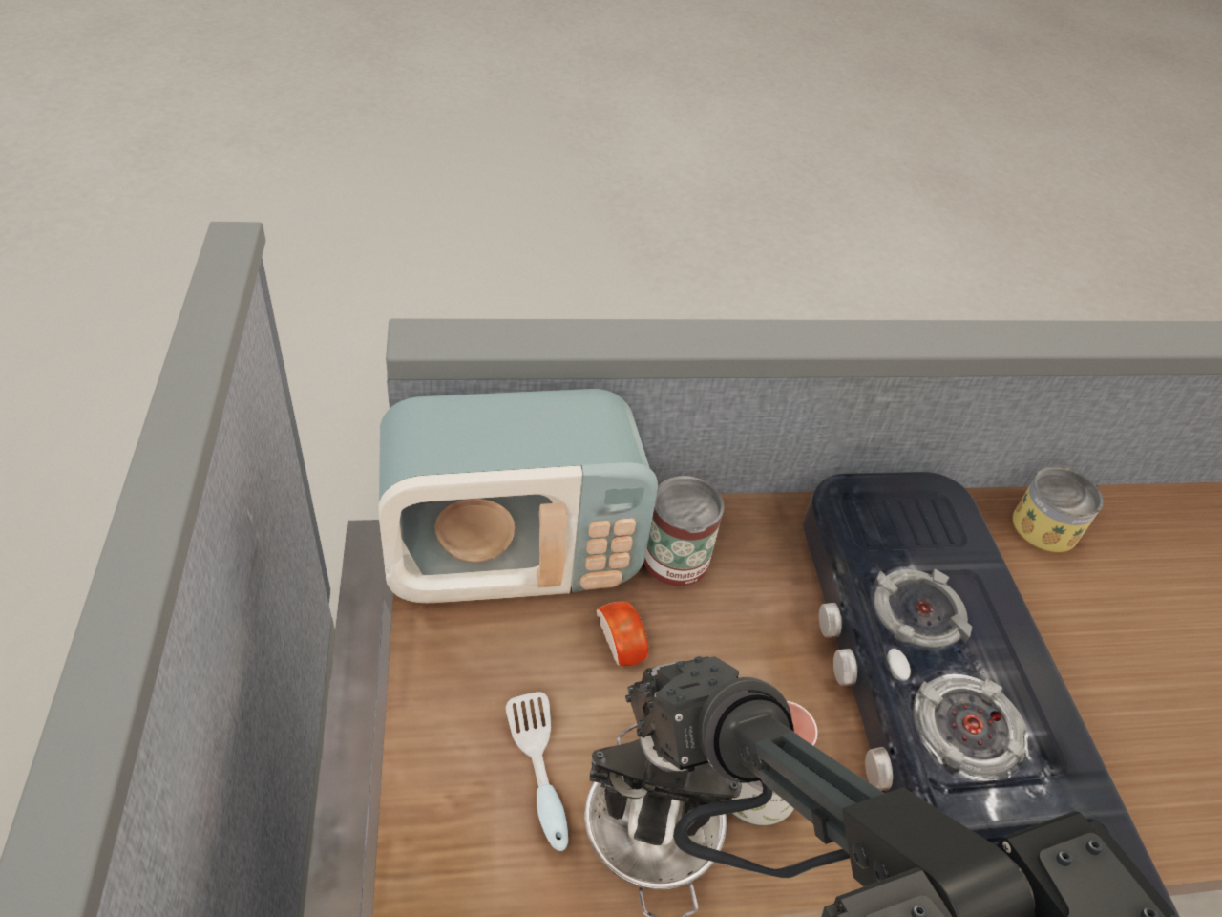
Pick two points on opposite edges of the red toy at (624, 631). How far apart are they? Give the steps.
True size ≈ 5.6 cm
Opposite edges: (612, 602), (637, 663)
Size in pixels = √((637 − 612)² + (663 − 602)²) = 66 px
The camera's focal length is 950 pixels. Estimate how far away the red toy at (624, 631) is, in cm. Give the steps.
Depth = focal length × true size / size in pixels = 950 × 5.6 / 66 = 80.6 cm
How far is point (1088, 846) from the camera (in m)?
0.311
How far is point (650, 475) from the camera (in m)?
0.746
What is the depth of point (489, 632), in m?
0.799
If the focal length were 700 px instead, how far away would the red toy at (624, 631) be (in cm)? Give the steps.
Depth = focal length × true size / size in pixels = 700 × 5.6 / 66 = 59.4 cm
